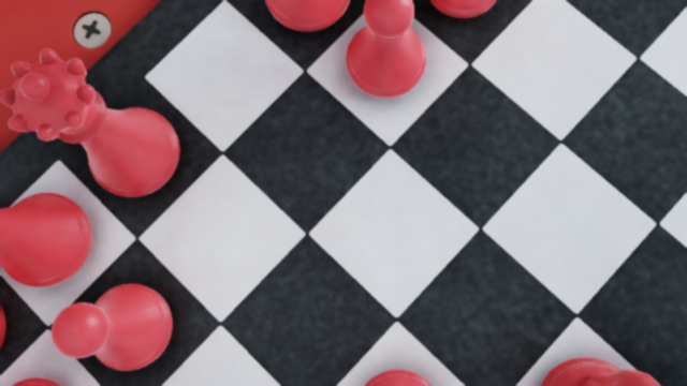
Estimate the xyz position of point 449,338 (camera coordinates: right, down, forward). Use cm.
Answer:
(1.8, 2.5, 10.5)

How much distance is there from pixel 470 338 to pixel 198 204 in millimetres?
53

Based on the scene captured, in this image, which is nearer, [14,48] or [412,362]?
[412,362]

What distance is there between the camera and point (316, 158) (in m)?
0.112

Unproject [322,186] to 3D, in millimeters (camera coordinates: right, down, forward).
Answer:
(-4, -1, 111)

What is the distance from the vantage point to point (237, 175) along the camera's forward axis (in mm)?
112

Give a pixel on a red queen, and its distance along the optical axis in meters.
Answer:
[121, 161], 0.102 meters

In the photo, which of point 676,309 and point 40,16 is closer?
point 676,309

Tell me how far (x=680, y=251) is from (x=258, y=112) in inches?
3.08

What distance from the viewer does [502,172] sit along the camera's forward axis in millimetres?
110

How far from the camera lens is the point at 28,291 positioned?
110 mm

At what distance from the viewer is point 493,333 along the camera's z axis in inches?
4.14

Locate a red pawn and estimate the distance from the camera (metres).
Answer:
(147, 323), 0.102 metres

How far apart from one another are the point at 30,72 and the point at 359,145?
54 mm

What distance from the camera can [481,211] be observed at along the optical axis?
0.358ft

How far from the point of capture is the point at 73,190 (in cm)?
11.3

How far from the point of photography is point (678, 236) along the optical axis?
0.107 metres

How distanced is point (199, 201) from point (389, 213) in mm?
34
